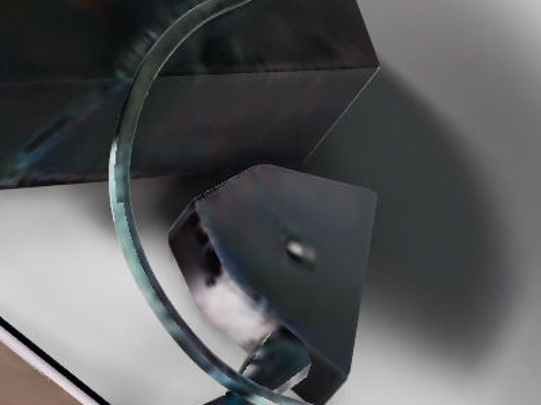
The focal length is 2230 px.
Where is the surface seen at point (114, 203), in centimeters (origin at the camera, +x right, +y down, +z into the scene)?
(-4.8, 0.0, 69.1)

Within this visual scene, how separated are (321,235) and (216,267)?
5.2 centimetres

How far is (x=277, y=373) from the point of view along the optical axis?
742 millimetres

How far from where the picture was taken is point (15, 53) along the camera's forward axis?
2.340ft

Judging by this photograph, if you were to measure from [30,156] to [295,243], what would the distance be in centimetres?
10.1

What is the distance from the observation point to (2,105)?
0.711 m

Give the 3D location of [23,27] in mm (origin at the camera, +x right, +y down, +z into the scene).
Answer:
(-80, -57, 724)

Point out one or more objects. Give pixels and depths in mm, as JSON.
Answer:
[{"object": "dark adapter", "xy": [271, 252], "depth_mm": 774}]

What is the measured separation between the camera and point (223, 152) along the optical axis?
809mm

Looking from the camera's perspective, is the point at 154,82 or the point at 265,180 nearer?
the point at 154,82

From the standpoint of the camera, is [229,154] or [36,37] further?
[229,154]

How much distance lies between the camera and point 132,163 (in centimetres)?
78.4

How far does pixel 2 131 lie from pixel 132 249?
2.71 inches

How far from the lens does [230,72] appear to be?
0.766 meters

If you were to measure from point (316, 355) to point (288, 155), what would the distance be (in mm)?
108

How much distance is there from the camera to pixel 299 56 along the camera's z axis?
0.792 metres

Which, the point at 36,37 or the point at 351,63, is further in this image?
the point at 351,63

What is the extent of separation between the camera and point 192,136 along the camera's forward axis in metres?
0.788
